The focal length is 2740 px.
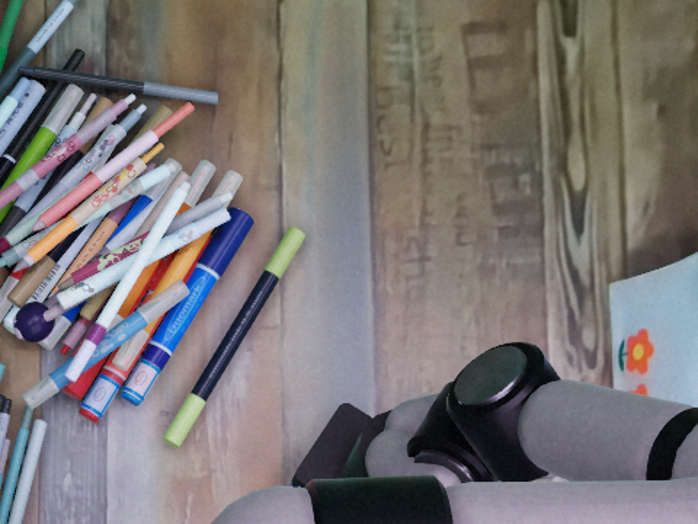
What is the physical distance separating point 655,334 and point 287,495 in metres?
0.615

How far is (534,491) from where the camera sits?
125.1 cm

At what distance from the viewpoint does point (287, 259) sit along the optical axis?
183.0 cm

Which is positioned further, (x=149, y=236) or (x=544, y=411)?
(x=149, y=236)

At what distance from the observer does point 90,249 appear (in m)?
1.823

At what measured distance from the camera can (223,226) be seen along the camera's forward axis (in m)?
1.827

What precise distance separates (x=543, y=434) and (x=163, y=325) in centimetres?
38.6

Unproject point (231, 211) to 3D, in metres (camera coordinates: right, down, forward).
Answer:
(-0.078, -0.034, 1.831)

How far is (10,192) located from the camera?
181.6cm

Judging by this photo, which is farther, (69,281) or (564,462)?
(69,281)

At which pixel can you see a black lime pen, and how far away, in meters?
(224, 350), 1.809 meters

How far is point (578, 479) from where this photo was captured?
1489mm

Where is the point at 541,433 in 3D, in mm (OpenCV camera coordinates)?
(106, 94, 1503)

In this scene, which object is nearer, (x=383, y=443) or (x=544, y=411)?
(x=544, y=411)

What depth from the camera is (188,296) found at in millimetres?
1813

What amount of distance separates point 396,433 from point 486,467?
0.078 meters

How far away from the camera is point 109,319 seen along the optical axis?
1770mm

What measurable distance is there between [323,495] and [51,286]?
0.621 metres
